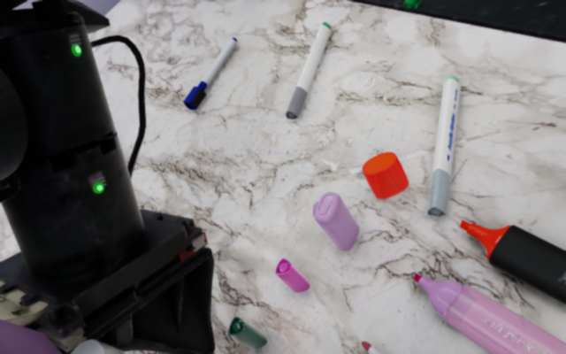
Say how far the grey capped white pen @ (452, 111) is from the light purple cylinder @ (339, 228). Use centimetres. Answer in a sentence.
My estimate is 12.9 centimetres.
Is the pink highlighter pen @ (522, 338) nearer the camera than the magenta cylinder @ (286, 269) is? (yes/no)
Yes.
For pixel (264, 37) and the red-orange highlighter cap @ (388, 180), which is farther from the camera? Answer in a sentence.
Pixel (264, 37) is the more distant one.
how much behind the grey capped white pen @ (452, 111) is pixel (250, 97)
Use centimetres. Answer in a sentence.
My estimate is 13.9 centimetres.
